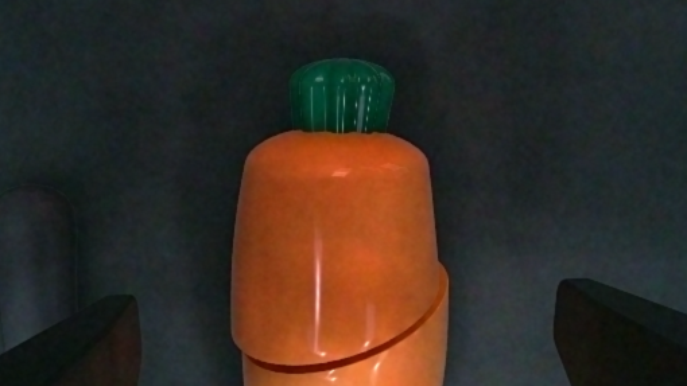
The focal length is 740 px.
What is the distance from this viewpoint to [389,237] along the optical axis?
0.11 metres

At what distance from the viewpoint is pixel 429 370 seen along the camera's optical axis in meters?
0.12

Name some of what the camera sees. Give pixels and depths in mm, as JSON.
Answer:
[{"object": "toy carrot", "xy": [357, 199], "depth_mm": 108}]

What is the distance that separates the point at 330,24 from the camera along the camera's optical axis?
137mm

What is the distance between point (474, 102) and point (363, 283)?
0.05 metres

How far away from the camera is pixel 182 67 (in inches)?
5.36

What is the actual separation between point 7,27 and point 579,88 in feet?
0.35

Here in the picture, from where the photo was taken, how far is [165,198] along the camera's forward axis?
140 mm

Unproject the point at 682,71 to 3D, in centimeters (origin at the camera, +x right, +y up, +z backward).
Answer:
(6.5, 2.3, -14.4)

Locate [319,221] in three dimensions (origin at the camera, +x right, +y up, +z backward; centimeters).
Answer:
(-0.3, -0.4, -10.8)

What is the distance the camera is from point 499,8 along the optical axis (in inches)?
5.47

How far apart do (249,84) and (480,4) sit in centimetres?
4.5

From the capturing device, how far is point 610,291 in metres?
0.10

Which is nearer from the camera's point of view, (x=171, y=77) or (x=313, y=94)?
(x=313, y=94)

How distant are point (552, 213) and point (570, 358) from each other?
0.152 ft

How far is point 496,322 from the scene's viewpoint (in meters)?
0.15

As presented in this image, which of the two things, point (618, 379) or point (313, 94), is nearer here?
point (618, 379)

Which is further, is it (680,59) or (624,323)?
(680,59)
